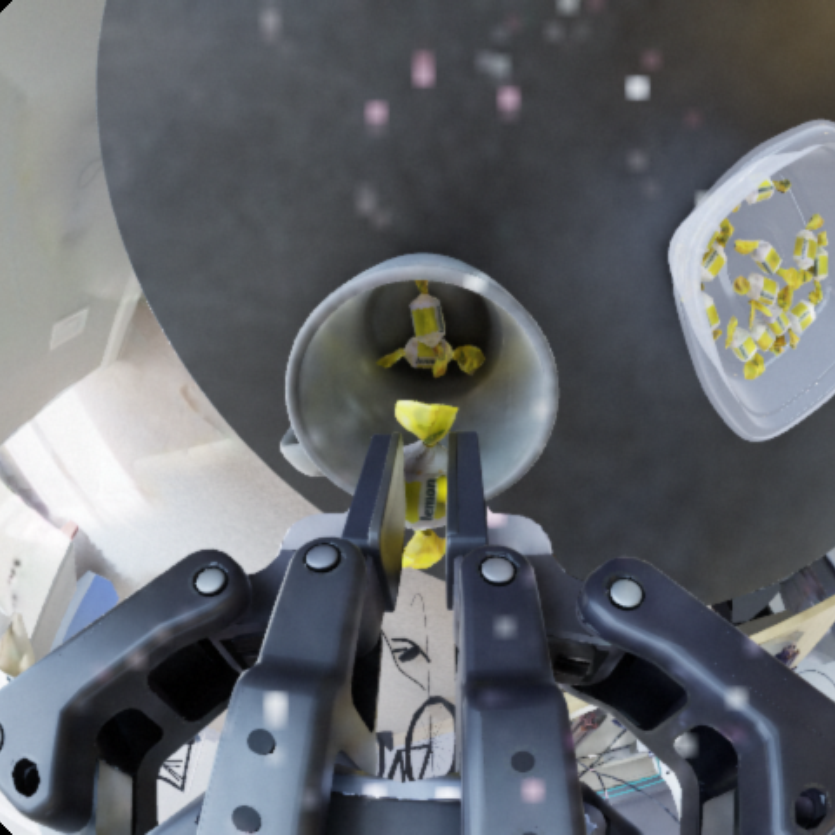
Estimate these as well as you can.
Q1. How far do I need to slide sideways to line up with the sweet @ column 761, row 256 (cm)?
A1. right: 19.8 centimeters

Q2. Which way in the onboard image, up or down, gets the tool pointing at the sweet @ column 761, row 256?
A2. up

Q3. Tell me the along-axis distance from the gripper's tips to the sweet @ column 761, row 256. [cm]
A3. 12.5 centimeters

